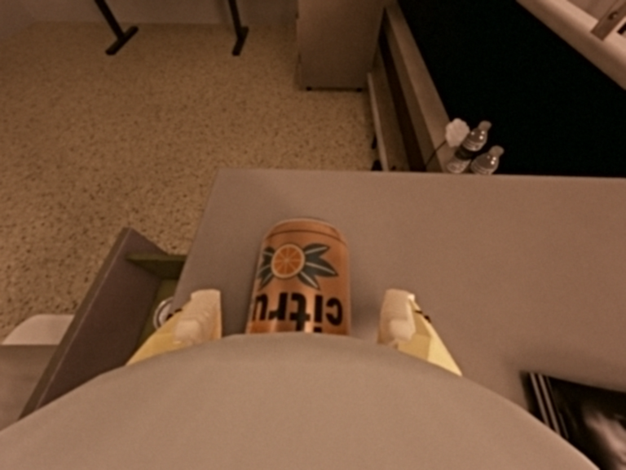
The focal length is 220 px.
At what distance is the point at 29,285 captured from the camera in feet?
3.510

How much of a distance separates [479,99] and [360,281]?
0.989 metres

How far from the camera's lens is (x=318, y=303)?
11.8 cm

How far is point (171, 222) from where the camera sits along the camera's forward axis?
4.100 ft

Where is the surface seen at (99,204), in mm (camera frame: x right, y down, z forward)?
(-1289, -184, 1313)

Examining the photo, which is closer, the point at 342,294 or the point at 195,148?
the point at 342,294

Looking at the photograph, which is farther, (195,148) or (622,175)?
(195,148)

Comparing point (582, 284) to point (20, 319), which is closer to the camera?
point (582, 284)

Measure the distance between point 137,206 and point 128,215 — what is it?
0.070 metres

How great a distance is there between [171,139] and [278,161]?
0.835m

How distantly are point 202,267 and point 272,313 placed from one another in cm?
11.0

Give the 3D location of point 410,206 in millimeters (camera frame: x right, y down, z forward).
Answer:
(101, -30, 227)

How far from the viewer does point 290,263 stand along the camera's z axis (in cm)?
12.7

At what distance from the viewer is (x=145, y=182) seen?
1.399 m

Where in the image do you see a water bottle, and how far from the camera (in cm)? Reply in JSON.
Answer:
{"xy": [487, 164], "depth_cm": 63.3}

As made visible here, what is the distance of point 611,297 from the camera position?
0.181 metres

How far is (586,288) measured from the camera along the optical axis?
184mm

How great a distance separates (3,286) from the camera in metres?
1.066
